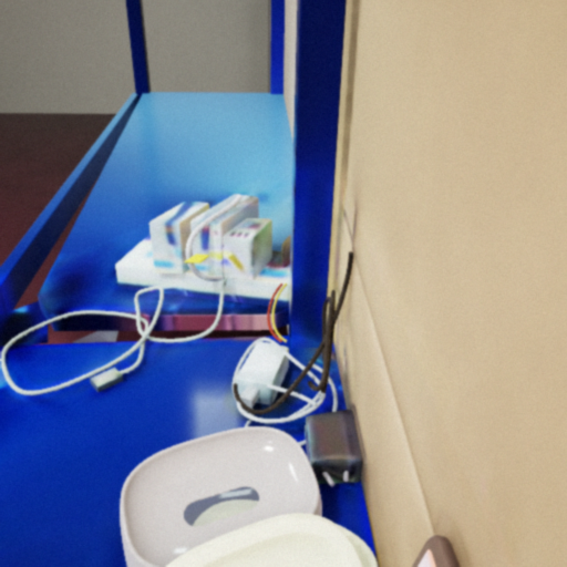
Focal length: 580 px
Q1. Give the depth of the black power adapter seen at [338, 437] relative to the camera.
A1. 0.474 m

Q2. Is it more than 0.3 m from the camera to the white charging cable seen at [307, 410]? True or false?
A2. true

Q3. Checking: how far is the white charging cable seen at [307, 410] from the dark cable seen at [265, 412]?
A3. 0.036 m

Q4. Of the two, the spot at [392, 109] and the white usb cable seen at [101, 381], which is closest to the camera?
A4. the spot at [392, 109]

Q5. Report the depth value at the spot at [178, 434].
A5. 0.510 m

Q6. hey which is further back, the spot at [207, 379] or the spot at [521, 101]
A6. the spot at [207, 379]

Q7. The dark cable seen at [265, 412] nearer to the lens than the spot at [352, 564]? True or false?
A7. false

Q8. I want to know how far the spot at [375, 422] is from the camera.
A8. 0.409 m

